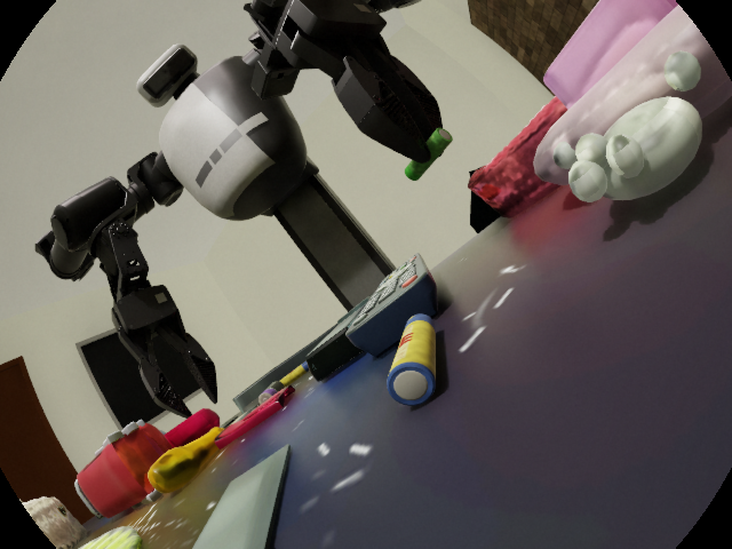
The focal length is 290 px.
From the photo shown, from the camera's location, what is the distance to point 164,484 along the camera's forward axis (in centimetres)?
10.4

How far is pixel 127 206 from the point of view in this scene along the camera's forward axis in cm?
31.2

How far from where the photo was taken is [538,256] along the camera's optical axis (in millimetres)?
84

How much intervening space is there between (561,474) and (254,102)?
1.928ft

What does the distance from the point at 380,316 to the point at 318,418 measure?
0.162ft

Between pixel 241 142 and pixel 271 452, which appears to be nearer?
pixel 271 452

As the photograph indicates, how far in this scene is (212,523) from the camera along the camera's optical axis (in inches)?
1.90

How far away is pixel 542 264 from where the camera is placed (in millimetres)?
74

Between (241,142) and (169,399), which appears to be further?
(241,142)

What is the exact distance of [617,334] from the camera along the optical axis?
0.03 metres

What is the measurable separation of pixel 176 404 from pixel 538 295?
0.37m

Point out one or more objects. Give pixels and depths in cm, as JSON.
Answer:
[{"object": "grey button remote", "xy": [381, 324], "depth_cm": 12.0}, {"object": "yellow battery", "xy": [412, 383], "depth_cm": 5.5}, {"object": "grey ruler", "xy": [244, 516], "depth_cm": 4.6}, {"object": "green battery", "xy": [437, 137], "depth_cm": 17.9}]

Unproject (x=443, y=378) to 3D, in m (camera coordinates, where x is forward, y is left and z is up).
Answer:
(0.061, -0.018, -0.024)

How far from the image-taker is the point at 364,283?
0.65 m

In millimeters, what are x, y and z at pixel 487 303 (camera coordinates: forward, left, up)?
(85, -39, -9)

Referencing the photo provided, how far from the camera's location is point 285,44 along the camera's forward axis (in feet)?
0.58

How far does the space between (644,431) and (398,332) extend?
107 mm

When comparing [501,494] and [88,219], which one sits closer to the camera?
[501,494]
